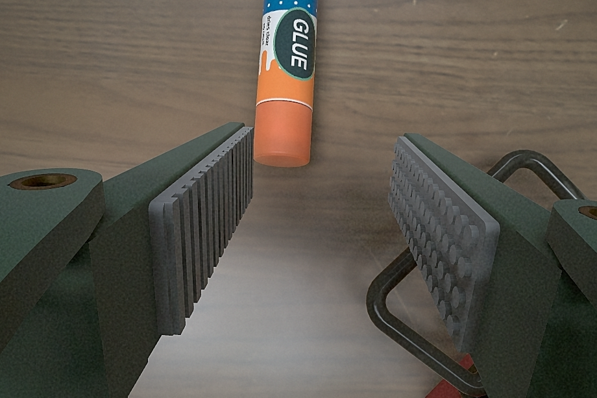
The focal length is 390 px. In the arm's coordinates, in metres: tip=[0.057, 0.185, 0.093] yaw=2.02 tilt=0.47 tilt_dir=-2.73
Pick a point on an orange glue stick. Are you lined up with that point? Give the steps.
Orange glue stick: pixel (281, 8)
Going straight down, the gripper lands at: (315, 199)
Offset right in the picture ≈ -0.021 m
Offset up in the picture ≈ 0.087 m
Picture right, in the arm's axes = (cos(yaw), sin(yaw)) = (cos(2.02), sin(2.02)) = (-0.434, 0.901)
Picture up, in the arm's axes = (-sin(yaw), cos(yaw)) = (-0.901, -0.434)
Move = offset right × picture right + offset up × picture up = -0.021 × (-0.434, 0.901) + 0.087 × (-0.901, -0.434) = (-0.069, -0.057) m
Target = tip + move = (0.057, 0.185) + (-0.069, -0.057) = (-0.012, 0.128) m
Length of the move = √((-0.069)² + (-0.057)²) = 0.089 m
Lined up (within 0.02 m)? 0.089 ≥ 0.02, so no
